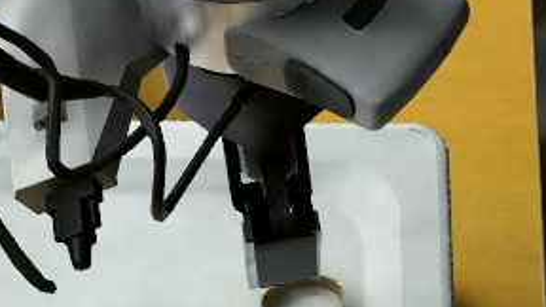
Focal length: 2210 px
The distance from the camera to pixel (x=154, y=237) is 111.7 cm.
From where the picture was taken, the tan rubber bands seen at (x=264, y=298) is about 108.9 cm away.
For pixel (x=239, y=124) versus pixel (x=336, y=169), closer to the camera is pixel (x=239, y=124).
The z-distance from the camera to pixel (x=306, y=302) is 109.5 cm.
Measured from the camera, pixel (x=349, y=133) is 114.1 cm away.
